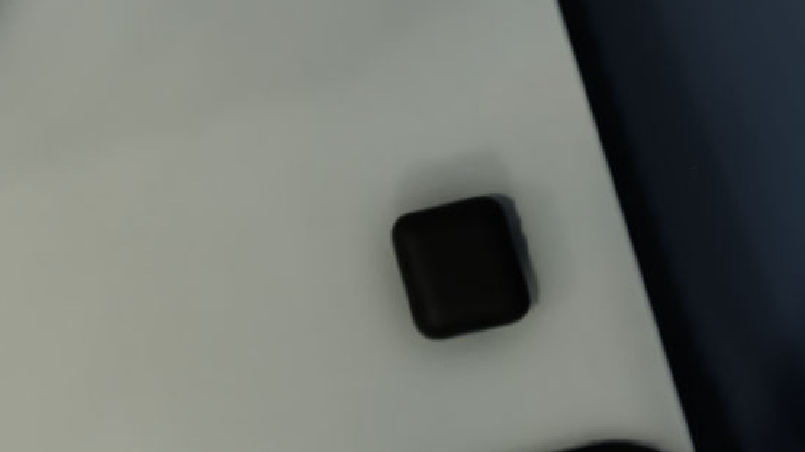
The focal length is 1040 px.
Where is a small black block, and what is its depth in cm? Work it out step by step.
Location: (488, 286)
Opposite edges: (442, 204), (478, 332)
Span in the image = √((478 − 442)² + (332 − 204)²) = 133 px
Physical span ≈ 2.2 cm
Distance from the camera = focal length × physical span / span in the image = 1040 × 2.2 / 133 = 17.2 cm
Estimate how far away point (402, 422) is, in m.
0.183
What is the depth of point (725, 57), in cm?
19.4
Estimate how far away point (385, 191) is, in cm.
18.8
